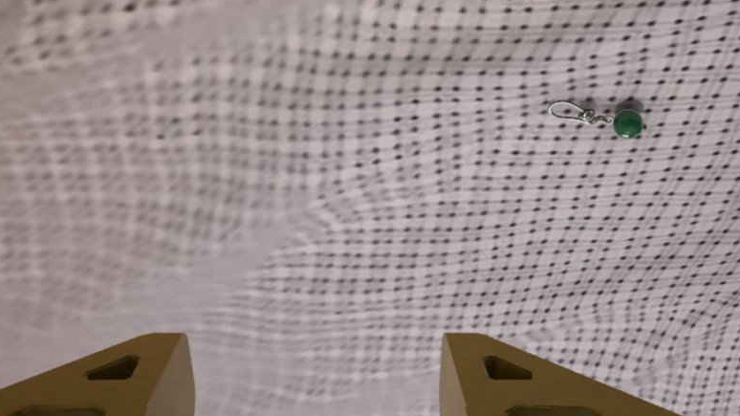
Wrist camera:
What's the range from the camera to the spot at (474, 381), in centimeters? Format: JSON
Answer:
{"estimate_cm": 12.4}
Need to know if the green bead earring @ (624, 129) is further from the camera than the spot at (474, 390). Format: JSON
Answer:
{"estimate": true}
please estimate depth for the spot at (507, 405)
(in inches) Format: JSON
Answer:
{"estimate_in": 4.7}
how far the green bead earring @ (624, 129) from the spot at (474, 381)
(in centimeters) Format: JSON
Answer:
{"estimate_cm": 24.9}
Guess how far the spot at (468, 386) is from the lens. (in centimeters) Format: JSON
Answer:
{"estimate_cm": 12.3}
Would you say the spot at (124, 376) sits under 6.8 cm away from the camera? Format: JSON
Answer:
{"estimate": false}
